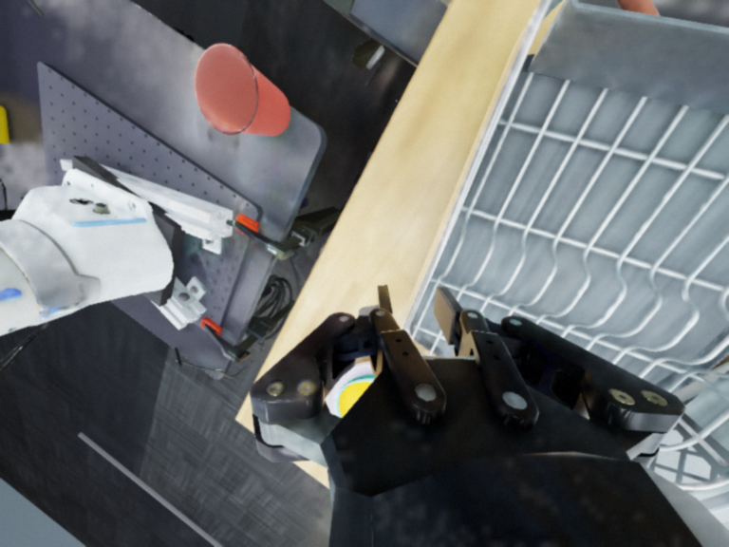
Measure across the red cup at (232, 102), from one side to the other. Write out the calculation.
Actual size ~ 7.9 cm
Opposite edges: (211, 125), (261, 74)
Size in the image = sqrt((261 - 211)**2 + (125 - 74)**2) = 71 px
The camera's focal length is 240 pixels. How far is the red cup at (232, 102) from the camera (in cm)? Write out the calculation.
Distance from the camera = focal length * actual size / size in the image = 240 * 7.9 / 71 = 26.7 cm
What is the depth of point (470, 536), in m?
0.031
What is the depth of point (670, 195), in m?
0.215
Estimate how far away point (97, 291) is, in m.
0.316
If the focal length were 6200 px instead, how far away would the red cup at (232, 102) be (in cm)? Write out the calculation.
Distance from the camera = focal length * actual size / size in the image = 6200 * 7.9 / 71 = 689.9 cm
